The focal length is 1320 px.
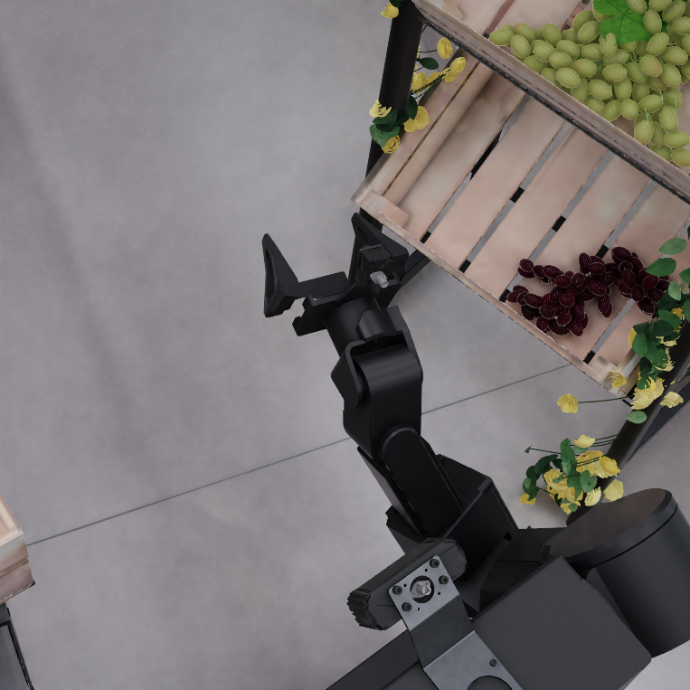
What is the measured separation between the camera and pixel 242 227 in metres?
2.316

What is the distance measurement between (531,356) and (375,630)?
0.562 metres

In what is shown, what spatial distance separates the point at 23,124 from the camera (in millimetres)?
2383

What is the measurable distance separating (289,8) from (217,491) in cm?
105.4

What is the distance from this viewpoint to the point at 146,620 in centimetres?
193.0

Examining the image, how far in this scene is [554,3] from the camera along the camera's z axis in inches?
59.74

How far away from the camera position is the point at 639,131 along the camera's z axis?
1413 millimetres

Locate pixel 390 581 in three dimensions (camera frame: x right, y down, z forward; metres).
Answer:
(0.034, 0.179, 1.000)

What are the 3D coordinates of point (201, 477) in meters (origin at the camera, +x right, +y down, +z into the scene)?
(-0.224, 0.207, 2.058)

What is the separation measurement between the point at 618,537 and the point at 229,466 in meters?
1.071

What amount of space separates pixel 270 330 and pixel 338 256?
0.197m

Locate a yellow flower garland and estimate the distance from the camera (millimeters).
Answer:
(420, 116), 1746 millimeters

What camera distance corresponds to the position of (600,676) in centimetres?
103.0

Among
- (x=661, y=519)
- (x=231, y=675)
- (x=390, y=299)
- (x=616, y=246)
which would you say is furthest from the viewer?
(x=231, y=675)

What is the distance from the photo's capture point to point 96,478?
203.8cm

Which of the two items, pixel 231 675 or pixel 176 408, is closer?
pixel 231 675

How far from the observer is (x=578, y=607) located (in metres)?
1.058

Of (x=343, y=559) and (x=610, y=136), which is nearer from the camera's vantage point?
(x=610, y=136)

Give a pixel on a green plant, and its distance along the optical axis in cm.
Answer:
[647,385], 165.9 cm
